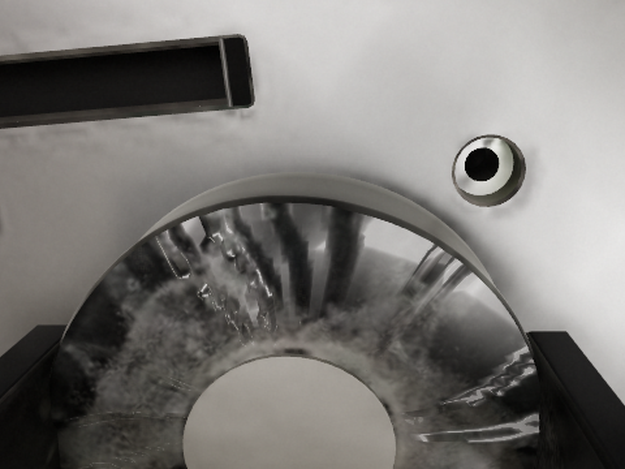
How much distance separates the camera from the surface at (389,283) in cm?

7.8 cm

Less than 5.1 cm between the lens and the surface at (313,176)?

No

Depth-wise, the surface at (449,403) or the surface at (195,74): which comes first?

The surface at (449,403)

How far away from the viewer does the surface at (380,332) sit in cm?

8.0 cm

